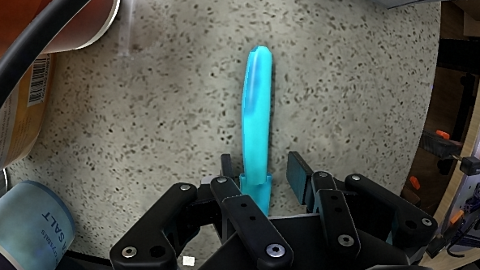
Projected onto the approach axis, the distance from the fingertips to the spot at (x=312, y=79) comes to 0.5 inches.
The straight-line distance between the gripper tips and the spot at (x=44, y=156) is 7.2 inches.
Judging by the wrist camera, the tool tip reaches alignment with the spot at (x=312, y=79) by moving up.
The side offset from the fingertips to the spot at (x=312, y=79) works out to 1.5 inches to the right.
